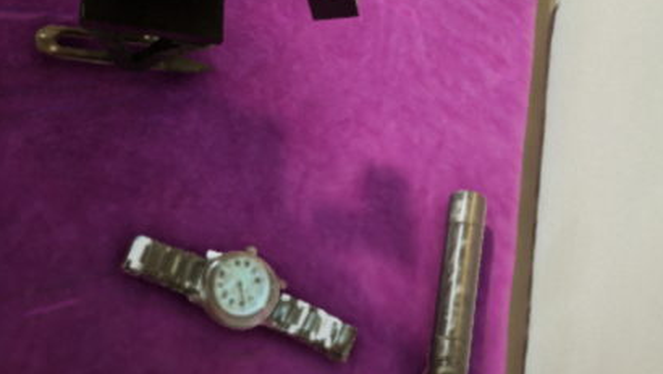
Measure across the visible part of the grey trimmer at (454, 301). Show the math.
Real size ~ 2.2 cm
Opposite edges: (435, 299), (475, 305)
Size in the image = sqrt((475 - 435)**2 + (305 - 299)**2) = 40 px
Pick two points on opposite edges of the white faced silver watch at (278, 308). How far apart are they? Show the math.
Real size ~ 11.9 cm
Opposite edges: (149, 238), (350, 347)
Size in the image = sqrt((350 - 149)**2 + (347 - 238)**2) = 229 px
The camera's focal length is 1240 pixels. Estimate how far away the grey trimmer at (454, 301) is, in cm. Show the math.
Depth = focal length * real size / size in the image = 1240 * 2.2 / 40 = 68.2 cm
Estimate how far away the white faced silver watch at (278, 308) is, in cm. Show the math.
Depth = focal length * real size / size in the image = 1240 * 11.9 / 229 = 64.4 cm
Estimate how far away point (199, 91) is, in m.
0.712
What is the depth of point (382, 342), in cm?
67.9
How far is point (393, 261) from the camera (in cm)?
70.6
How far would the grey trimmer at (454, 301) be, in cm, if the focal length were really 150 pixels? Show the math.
Depth = focal length * real size / size in the image = 150 * 2.2 / 40 = 8.2 cm
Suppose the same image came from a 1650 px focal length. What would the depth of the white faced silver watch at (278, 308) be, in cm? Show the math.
Depth = focal length * real size / size in the image = 1650 * 11.9 / 229 = 85.7 cm
